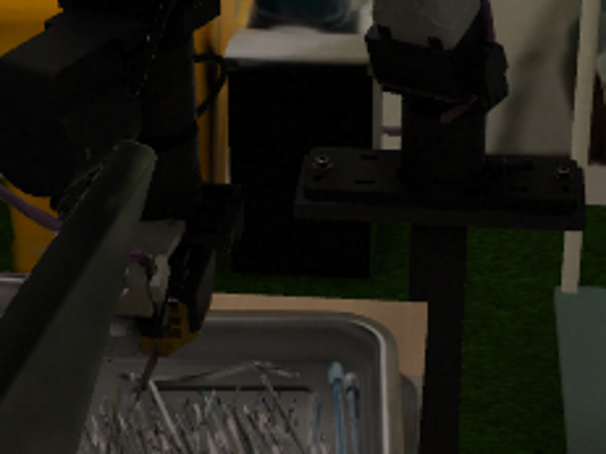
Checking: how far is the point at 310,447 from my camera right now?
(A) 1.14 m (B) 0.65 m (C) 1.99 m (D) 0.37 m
A
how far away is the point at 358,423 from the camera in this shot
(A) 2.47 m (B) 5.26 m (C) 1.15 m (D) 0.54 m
C
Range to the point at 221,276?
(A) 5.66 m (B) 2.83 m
B
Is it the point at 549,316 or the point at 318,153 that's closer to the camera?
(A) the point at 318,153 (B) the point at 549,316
A
